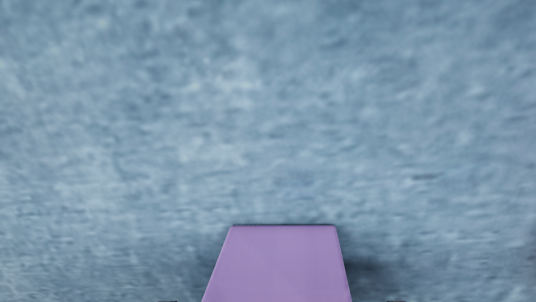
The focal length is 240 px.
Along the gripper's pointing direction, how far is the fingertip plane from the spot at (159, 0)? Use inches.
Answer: roughly 0.7 in
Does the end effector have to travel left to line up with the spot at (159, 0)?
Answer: yep
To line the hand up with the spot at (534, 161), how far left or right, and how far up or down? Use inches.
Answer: right 4.2 in and up 2.3 in
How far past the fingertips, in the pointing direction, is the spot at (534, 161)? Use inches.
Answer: roughly 0.7 in
